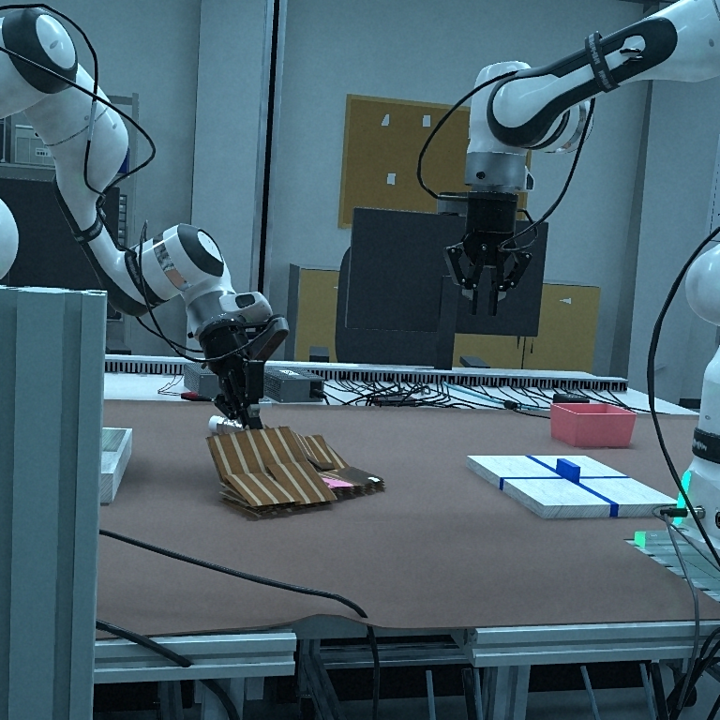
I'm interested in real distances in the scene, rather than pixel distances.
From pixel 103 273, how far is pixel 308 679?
1.10 metres

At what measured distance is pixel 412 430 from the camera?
76.53 inches

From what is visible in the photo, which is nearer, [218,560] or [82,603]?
[82,603]

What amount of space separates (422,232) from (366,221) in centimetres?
17.1

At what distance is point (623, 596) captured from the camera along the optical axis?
43.42 inches

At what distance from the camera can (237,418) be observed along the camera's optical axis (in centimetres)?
146.5

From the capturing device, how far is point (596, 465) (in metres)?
1.67

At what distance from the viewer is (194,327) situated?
4.909 ft

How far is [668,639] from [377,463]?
689 mm

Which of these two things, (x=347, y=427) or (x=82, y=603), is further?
(x=347, y=427)

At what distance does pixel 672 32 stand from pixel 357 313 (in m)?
1.64

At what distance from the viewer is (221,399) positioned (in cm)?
149.8

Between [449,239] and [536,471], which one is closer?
[536,471]

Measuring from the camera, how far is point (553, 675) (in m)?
2.42

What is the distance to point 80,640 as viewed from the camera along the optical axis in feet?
2.10

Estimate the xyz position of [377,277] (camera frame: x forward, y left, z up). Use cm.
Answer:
(272.2, -5.0, 24.1)

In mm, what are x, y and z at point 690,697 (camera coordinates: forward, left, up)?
(2371, -835, -854)
